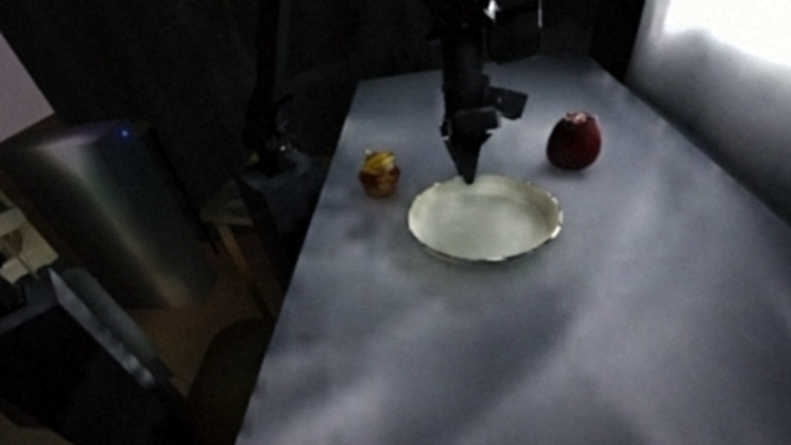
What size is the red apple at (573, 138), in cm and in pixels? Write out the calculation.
True span: about 8.3 cm
Opposite edges: (573, 114), (573, 172)
Span in the image = 172 - 114 = 58 px
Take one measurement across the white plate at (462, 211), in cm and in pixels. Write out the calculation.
True span: about 19.6 cm
Opposite edges: (407, 220), (561, 220)
Span in the image = 561 - 407 = 154 px
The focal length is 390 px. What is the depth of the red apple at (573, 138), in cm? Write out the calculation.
Depth = focal length * true span / span in the image = 390 * 8.3 / 58 = 55.8 cm
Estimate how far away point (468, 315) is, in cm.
42.8
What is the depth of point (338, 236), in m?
0.578
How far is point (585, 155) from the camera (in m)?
0.568
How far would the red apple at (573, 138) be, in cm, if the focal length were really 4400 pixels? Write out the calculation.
Depth = focal length * true span / span in the image = 4400 * 8.3 / 58 = 629.7 cm
